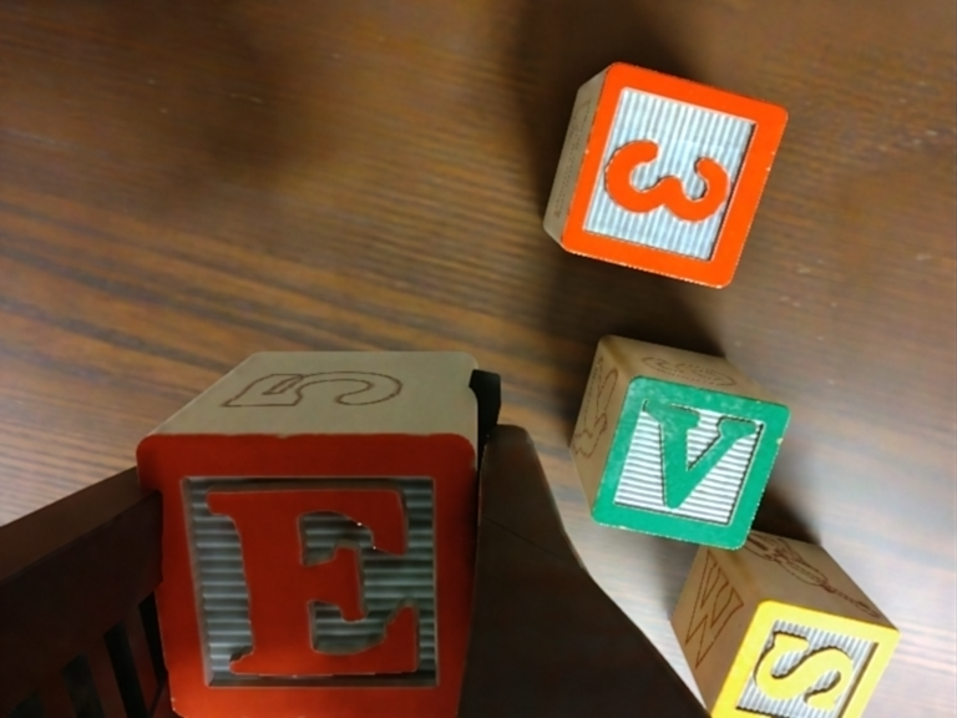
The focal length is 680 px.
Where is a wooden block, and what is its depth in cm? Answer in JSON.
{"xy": [653, 152], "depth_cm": 10.8}
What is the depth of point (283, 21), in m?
0.13
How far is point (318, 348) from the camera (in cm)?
14.8
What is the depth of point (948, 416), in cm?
15.3
